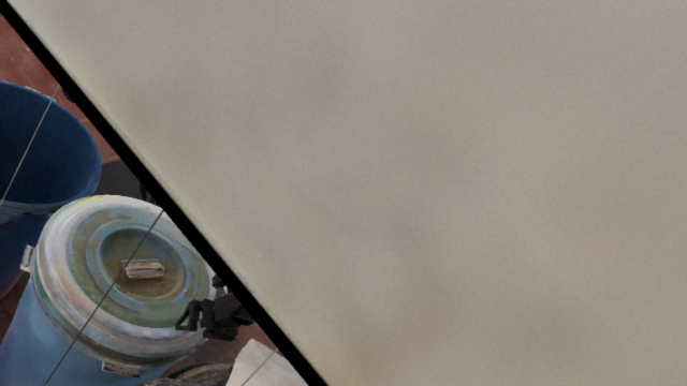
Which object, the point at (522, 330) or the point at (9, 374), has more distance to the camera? point at (9, 374)
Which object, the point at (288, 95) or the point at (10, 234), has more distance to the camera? point at (10, 234)
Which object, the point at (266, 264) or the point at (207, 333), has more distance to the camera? point at (207, 333)
